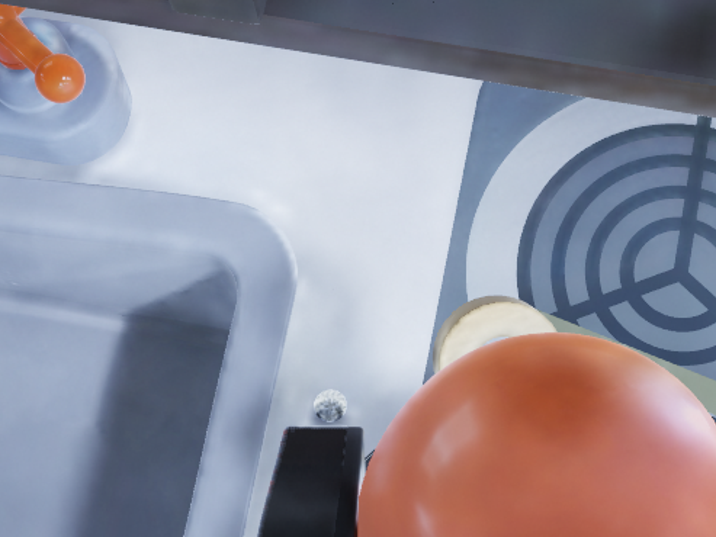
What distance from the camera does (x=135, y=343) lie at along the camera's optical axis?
454 mm

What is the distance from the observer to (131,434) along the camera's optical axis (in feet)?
1.458

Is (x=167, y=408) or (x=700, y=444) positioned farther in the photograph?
(x=167, y=408)

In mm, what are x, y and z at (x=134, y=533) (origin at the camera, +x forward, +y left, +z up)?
(434, 71, -84)

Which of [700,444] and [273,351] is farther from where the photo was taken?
[273,351]

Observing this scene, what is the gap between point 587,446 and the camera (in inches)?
3.56

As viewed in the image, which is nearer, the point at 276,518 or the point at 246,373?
the point at 276,518

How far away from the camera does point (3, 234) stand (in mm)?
397

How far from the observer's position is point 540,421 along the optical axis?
0.092 m

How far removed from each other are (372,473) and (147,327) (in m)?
0.364

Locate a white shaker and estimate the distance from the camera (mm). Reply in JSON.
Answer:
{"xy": [540, 475], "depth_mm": 89}

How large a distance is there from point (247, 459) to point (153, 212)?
0.076 m

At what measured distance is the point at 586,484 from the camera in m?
0.089

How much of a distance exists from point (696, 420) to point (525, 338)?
13mm

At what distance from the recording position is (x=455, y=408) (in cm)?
9.4

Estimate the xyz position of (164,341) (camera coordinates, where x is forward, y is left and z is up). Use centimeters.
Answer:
(45.4, 6.4, -2.4)

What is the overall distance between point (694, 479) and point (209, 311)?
35.2 centimetres

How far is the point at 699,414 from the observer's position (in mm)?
94
